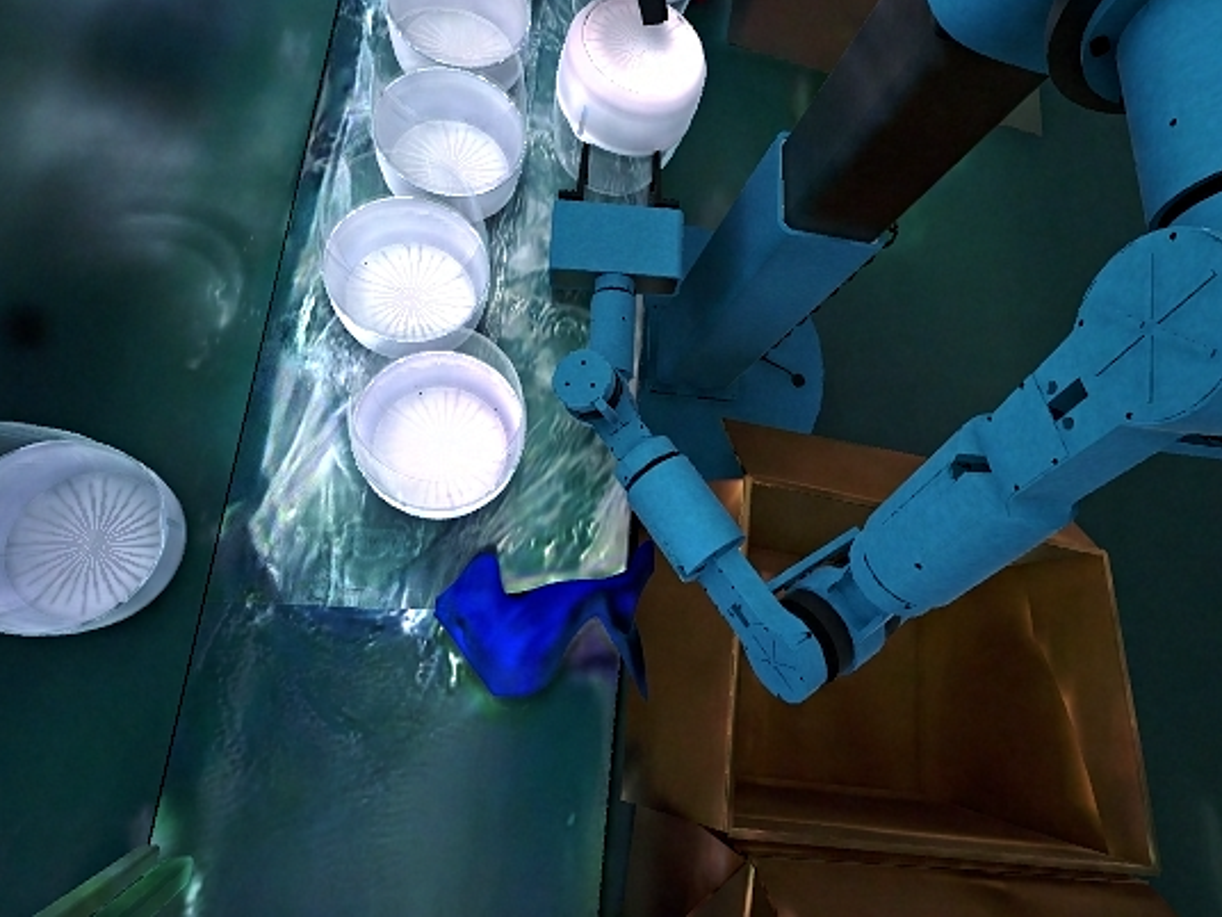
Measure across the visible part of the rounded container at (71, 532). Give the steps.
Actual size: about 15.4 cm
Opposite edges: (9, 633), (39, 426)
Apparent size = sqrt((39 - 9)^2 + (633 - 426)^2) = 209 px
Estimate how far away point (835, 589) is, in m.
0.612
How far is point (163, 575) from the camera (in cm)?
65.0
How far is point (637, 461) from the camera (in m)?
0.659
